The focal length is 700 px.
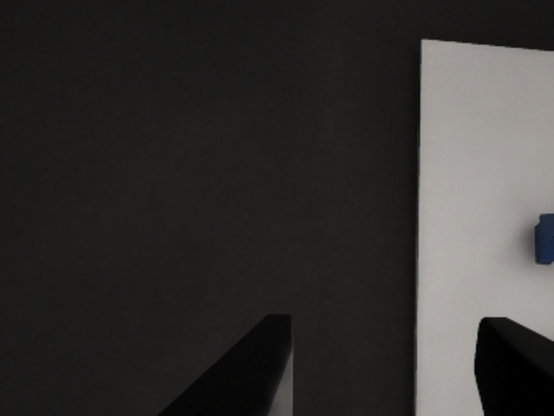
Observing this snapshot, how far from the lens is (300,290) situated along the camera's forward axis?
12.59 inches

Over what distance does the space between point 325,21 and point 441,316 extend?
17.2 cm

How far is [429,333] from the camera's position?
307mm

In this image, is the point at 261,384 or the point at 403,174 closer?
the point at 261,384

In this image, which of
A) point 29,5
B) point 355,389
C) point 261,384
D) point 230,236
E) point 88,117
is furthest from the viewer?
point 29,5

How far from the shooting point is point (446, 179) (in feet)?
1.107

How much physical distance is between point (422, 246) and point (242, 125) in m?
0.109

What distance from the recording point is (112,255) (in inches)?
12.78

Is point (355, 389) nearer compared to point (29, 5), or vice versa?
point (355, 389)

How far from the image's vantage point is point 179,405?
0.075 m

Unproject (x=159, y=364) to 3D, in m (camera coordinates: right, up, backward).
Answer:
(-0.051, -0.068, -0.305)

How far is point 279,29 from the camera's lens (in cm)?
37.8

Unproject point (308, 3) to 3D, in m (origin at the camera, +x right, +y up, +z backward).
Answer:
(0.017, 0.112, -0.385)

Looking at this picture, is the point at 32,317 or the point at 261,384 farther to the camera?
the point at 32,317

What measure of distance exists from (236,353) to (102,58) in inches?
12.03

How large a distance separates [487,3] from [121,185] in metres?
0.224

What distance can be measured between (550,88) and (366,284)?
0.145m

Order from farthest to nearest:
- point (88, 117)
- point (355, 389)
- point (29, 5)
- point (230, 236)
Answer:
point (29, 5), point (88, 117), point (230, 236), point (355, 389)

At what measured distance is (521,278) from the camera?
0.318m

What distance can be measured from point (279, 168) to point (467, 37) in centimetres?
13.0

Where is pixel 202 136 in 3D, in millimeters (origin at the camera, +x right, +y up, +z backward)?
(-37, 36, -351)

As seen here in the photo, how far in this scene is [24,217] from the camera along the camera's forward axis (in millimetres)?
331

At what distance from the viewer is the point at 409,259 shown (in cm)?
32.7
